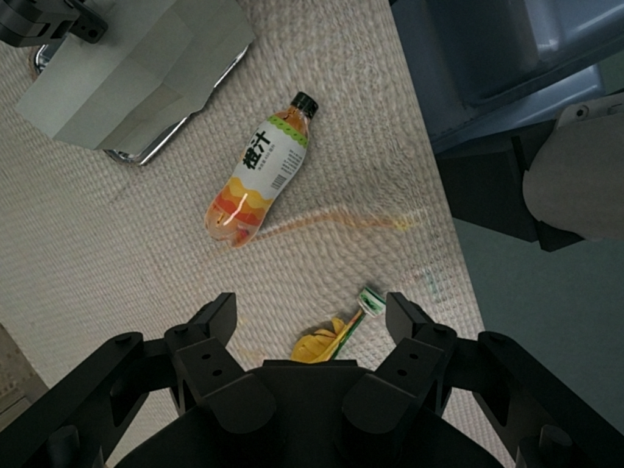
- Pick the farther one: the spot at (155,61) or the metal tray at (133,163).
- Farther: the metal tray at (133,163)
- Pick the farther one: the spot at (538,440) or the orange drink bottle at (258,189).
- Farther: the orange drink bottle at (258,189)
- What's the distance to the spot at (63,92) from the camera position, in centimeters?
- Close to 23 centimeters.
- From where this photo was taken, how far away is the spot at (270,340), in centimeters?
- Maybe 42 centimeters.
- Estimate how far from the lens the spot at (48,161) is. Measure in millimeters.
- Estimated at 367 millimeters.
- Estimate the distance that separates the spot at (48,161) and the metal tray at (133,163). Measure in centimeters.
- Close to 14 centimeters.
